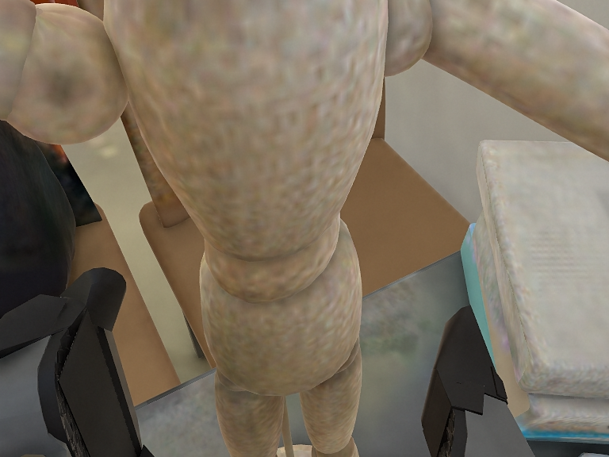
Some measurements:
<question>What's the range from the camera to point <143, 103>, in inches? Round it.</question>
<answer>3 in</answer>
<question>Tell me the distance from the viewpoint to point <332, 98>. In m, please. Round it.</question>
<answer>0.07 m</answer>
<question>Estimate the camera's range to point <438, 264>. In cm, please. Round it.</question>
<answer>38 cm</answer>
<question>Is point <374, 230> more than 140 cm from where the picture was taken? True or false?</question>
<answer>False</answer>
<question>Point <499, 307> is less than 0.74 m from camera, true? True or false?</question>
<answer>True</answer>
